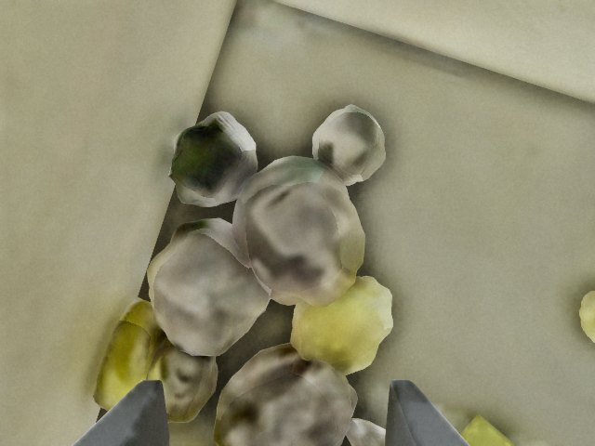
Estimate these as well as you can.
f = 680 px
Query: What's the length of the vector from pixel (198, 223) to pixel (131, 134) (mm)? Digits only.
Result: 33
Query: Estimate, in the real 3D scene, the distance from pixel (584, 361) to pixel (400, 375). Report lengths in mm. Digits only.
Result: 49
Query: Guess how far pixel (198, 223) is from the lens. Report lengths in mm. Digits only.
Result: 175
Query: Guess how far pixel (584, 361) is from the lens. Report lengths in mm. Digits only.
Result: 181
Query: Pixel (239, 25) to pixel (176, 134), how far (mm)? Digits only.
Result: 37
Query: Say the depth of pixel (131, 134). Report lengths in mm. Digits only.
Result: 151
